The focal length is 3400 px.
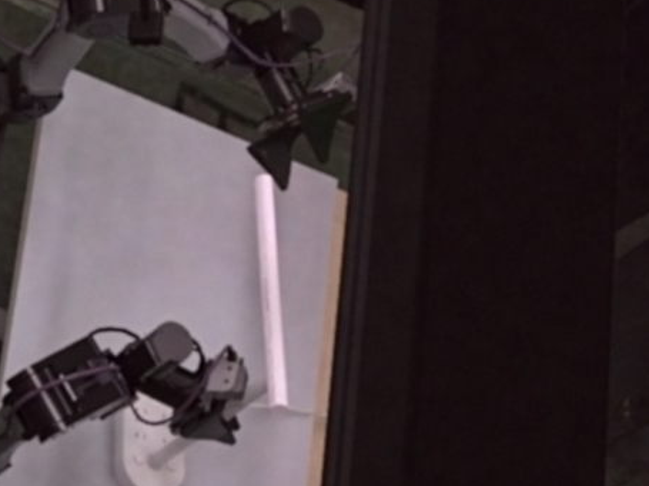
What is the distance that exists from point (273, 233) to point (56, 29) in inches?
15.74

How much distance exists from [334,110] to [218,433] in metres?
0.48

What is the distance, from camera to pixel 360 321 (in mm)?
3308

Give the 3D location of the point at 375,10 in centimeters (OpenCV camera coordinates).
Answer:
(5.3, -24.1, 352.8)

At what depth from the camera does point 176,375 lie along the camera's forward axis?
177.80 inches

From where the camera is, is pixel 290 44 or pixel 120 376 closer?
pixel 120 376

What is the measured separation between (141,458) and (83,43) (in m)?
0.58

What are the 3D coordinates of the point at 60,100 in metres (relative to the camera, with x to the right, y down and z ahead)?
(-0.366, -0.198, 4.730)

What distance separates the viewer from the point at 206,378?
442.8cm

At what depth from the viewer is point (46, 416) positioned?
13.764 feet

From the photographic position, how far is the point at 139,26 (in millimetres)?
4216

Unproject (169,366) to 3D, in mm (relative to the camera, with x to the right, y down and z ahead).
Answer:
(-203, 162, 4454)

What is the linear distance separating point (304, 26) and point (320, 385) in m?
0.60

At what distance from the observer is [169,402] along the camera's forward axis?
452.5 centimetres

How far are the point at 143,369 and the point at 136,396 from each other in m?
0.05

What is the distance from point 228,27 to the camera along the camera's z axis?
184.38 inches

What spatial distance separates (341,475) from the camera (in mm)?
3219

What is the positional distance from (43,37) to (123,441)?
57.0 centimetres

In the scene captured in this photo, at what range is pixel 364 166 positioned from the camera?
340.5 cm
